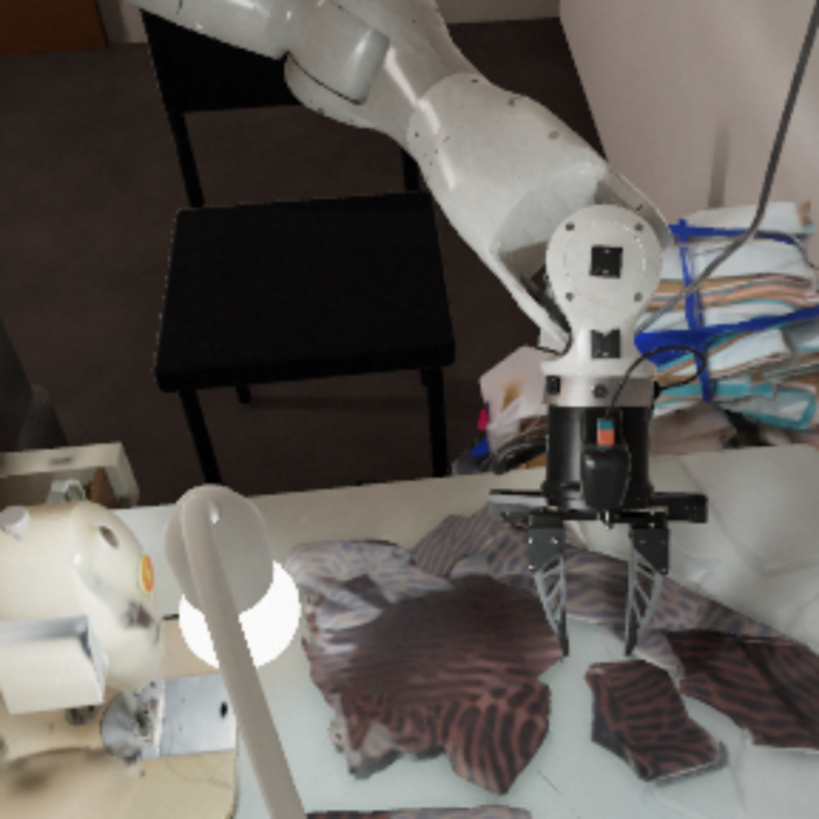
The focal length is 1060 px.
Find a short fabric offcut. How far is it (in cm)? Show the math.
Pixel: (655, 726)
Opposite edges: (599, 662), (676, 773)
Size in the image = √((676 − 599)² + (773 − 662)²) = 135 px
Actual size ≈ 10.1 cm
Depth = focal length × actual size ÷ size in the image = 1060 × 10.1 ÷ 135 = 79.3 cm
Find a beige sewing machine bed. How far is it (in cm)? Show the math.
Pixel: (186, 700)
Opposite edges: (197, 676), (197, 753)
Size in the image = 753 − 676 = 77 px
Actual size ≈ 5.9 cm
Depth = focal length × actual size ÷ size in the image = 1060 × 5.9 ÷ 77 = 81.2 cm
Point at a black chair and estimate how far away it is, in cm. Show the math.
Pixel: (220, 302)
Opposite edges: (171, 247), (440, 237)
Size in the image = √((440 − 171)² + (247 − 237)²) = 269 px
Actual size ≈ 41.8 cm
Depth = focal length × actual size ÷ size in the image = 1060 × 41.8 ÷ 269 = 164.7 cm
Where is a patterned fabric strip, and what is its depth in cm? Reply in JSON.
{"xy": [789, 681], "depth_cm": 78.8}
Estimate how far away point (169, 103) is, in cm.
160.2
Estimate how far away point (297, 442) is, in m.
1.99
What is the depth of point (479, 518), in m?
0.89
